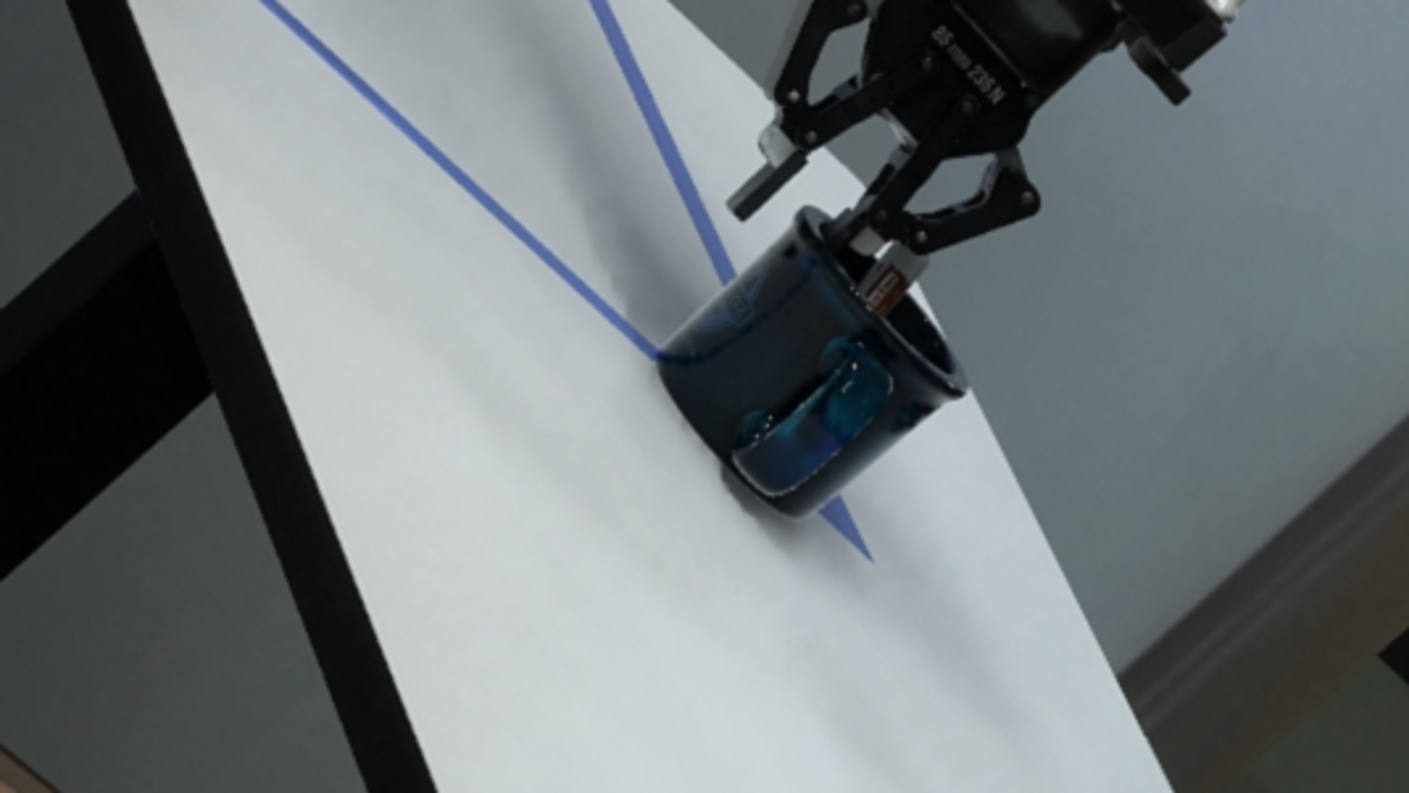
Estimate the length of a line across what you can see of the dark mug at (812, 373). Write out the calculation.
Real size ~ 9.6 cm
Edge pixels: (729, 284), (885, 452)
Size in the image = sqrt((885 - 729)**2 + (452 - 284)**2) = 229 px
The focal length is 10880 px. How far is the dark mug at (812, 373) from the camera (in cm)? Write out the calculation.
Distance = focal length * real size / size in the image = 10880 * 9.6 / 229 = 456.1 cm
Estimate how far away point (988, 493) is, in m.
4.978
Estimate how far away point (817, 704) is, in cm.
434.2
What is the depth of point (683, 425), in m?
4.521
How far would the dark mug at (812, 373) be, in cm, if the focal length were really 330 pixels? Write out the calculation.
Distance = focal length * real size / size in the image = 330 * 9.6 / 229 = 13.8 cm
